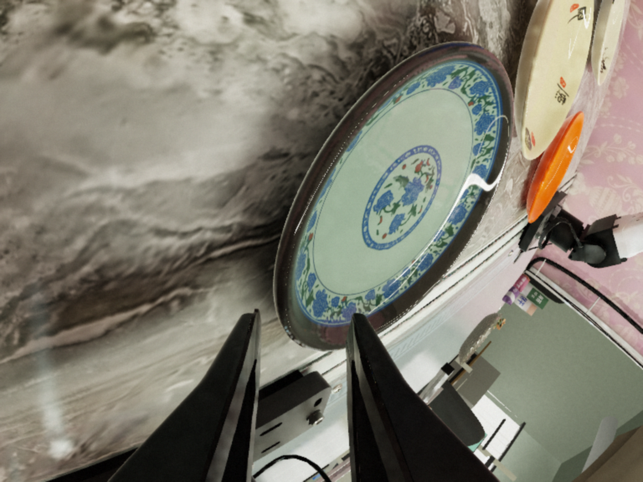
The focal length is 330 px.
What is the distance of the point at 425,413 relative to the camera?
0.193 feet

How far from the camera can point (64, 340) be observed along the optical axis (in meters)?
0.077

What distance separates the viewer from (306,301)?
5.07 inches

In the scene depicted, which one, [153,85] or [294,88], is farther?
[294,88]

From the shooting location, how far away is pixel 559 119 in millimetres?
219

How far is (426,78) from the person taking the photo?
0.322 ft

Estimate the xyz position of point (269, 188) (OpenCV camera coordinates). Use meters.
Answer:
(-0.016, -0.016, 0.100)

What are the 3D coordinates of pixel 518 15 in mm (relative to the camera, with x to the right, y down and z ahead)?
(108, -123, 130)

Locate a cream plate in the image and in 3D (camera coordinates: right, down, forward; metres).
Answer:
(606, 47), at (0.393, -0.267, 0.282)

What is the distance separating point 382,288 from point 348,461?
75.0 cm

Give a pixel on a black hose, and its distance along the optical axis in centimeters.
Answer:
[605, 299], 63.0 centimeters

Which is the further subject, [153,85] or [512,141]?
[512,141]

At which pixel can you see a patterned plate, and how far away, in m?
(412, 201), 0.151 m

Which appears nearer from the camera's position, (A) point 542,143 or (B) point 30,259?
(B) point 30,259

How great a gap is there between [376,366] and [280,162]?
0.207ft

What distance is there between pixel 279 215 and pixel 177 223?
0.035 metres

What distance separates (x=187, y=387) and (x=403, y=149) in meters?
0.137

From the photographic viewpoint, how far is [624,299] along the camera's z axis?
0.614 meters

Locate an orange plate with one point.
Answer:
(548, 181)

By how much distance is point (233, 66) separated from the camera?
70 mm

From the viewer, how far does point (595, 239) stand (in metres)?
0.402
